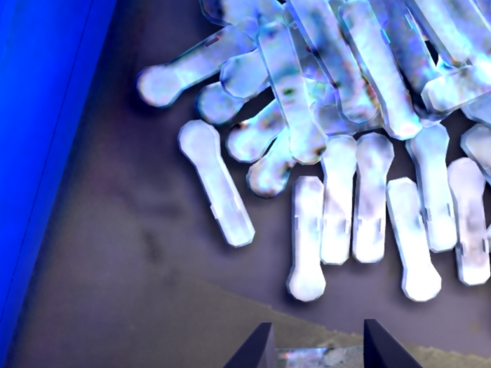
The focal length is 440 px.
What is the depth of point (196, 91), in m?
0.13
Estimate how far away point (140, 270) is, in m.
0.14
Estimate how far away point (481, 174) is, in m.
0.13
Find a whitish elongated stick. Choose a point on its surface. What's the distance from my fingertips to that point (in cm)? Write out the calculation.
Where the fingertips would meet: at (318, 340), depth: about 11.4 cm
Whitish elongated stick: at (308, 249), depth: about 13.6 cm
Forward = object depth - fingertip depth = 13.6 - 11.4 = 2.2 cm
Right of the fingertips: about -0.2 cm
Down from the fingertips: about -2.0 cm
Distance = sqrt(forward^2 + right^2 + down^2) = sqrt(2.2^2 + (-0.2)^2 + (-2.0)^2) = 3.0 cm
